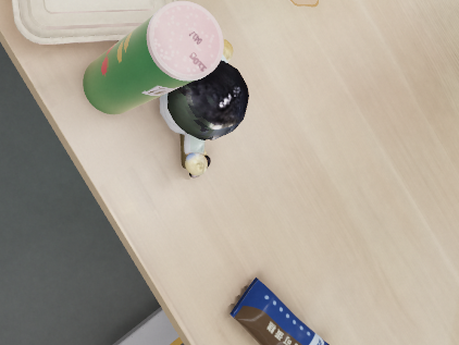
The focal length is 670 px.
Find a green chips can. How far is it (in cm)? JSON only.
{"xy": [122, 72], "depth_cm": 62.2}
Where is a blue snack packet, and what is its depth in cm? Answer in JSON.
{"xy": [268, 332], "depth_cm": 72.8}
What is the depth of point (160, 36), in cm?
55.8
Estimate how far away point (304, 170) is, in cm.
82.4
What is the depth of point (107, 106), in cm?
70.8
